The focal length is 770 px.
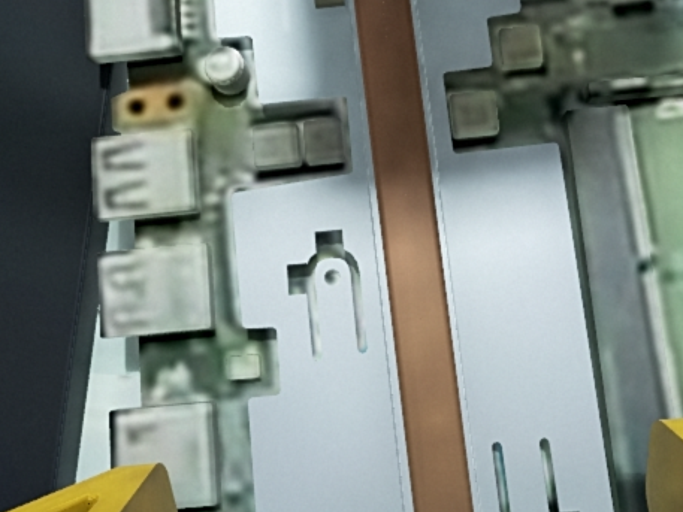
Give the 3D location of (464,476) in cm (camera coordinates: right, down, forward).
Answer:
(1.7, 3.0, 10.9)

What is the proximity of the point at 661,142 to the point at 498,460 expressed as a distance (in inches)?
2.10

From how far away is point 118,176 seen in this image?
0.392 ft

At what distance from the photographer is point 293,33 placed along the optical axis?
0.12 metres

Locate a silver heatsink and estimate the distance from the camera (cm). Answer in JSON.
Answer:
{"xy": [383, 38], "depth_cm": 11.5}

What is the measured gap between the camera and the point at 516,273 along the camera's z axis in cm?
11.2

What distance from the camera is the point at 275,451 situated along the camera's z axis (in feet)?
0.37

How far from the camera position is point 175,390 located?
12.0 cm

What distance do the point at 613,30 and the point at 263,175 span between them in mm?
59

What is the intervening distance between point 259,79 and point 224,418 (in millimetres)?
51

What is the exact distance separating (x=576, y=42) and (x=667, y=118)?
0.060 ft

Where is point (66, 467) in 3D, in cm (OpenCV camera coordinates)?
(-4.2, 3.2, 12.6)

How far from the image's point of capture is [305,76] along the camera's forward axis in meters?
0.12

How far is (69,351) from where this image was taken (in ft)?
0.41

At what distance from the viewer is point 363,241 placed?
0.376ft
